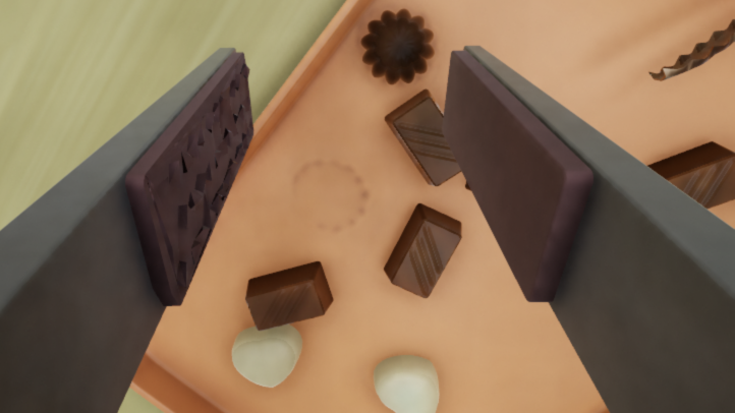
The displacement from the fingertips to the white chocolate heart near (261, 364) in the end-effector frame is 4.0 centimetres left, 14.3 centimetres down and 3.5 centimetres forward.
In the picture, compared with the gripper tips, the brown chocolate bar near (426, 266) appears lower.
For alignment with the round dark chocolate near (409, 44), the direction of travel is right.
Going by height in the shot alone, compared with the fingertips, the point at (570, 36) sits higher.
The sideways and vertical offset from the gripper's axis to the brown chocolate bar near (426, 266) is 3.4 centimetres right and 9.1 centimetres down.
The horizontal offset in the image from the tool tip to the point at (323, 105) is 1.0 centimetres left.
